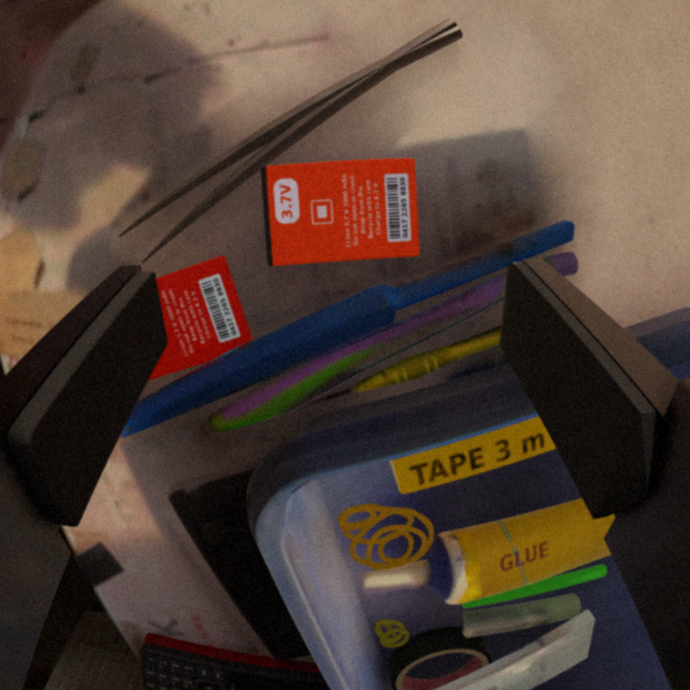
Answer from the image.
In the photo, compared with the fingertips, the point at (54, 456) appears lower.
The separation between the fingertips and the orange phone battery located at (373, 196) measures 8.6 centimetres.
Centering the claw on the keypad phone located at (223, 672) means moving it 6.4 centimetres left and 21.3 centimetres down.
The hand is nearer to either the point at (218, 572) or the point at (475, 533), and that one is the point at (475, 533).
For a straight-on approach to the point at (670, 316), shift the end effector 13.7 centimetres right and 4.3 centimetres down.
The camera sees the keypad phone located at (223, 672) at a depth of 19.0 centimetres.
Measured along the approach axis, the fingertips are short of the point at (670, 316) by 7.1 centimetres.
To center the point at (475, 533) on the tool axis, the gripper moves 5.3 centimetres right and 12.2 centimetres down.
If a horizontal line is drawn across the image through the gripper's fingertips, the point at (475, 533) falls below it.
